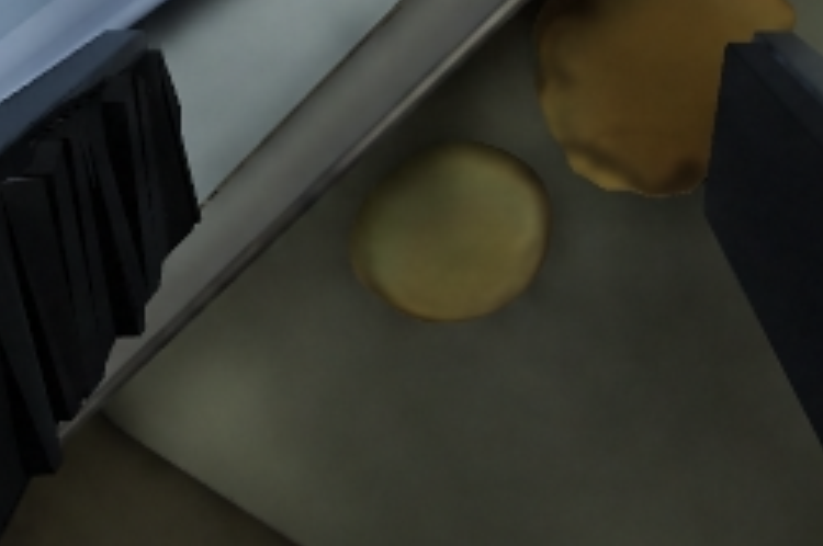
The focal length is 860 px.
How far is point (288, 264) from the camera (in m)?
0.179
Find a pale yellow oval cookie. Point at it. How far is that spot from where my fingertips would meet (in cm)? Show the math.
Where the fingertips would meet: pixel (449, 127), depth: about 8.8 cm
Pale yellow oval cookie: pixel (488, 241), depth: about 16.8 cm
Ahead = object depth - fingertip depth = 16.8 - 8.8 = 8.0 cm
Right of the fingertips: about 0.6 cm
Down from the fingertips: about 1.8 cm
Total distance = sqrt(ahead^2 + right^2 + down^2) = sqrt(8.0^2 + 0.6^2 + 1.8^2) = 8.2 cm
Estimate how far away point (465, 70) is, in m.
0.160
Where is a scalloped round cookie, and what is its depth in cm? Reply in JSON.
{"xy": [607, 110], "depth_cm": 14.9}
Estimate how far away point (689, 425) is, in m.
0.199
